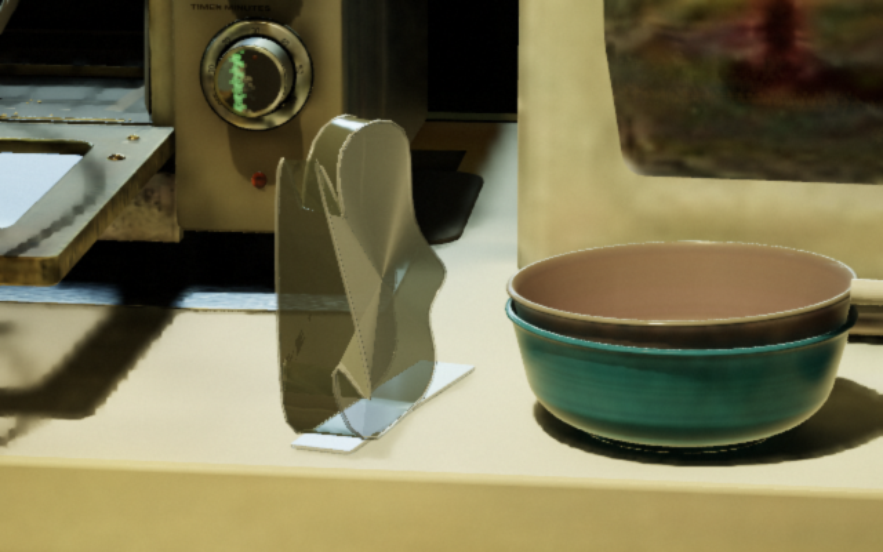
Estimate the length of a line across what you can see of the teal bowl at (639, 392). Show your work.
Real span ≈ 10.0 cm
Edge pixels: (525, 374), (834, 379)
Span in the image = √((834 − 525)² + (379 − 374)²) = 309 px
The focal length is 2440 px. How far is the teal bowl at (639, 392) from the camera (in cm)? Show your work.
Depth = focal length × real span ÷ span in the image = 2440 × 10.0 ÷ 309 = 79.0 cm
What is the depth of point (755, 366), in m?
0.766
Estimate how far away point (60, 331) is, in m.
0.949
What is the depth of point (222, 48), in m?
0.957
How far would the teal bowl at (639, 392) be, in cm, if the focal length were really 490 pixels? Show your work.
Depth = focal length × real span ÷ span in the image = 490 × 10.0 ÷ 309 = 15.9 cm
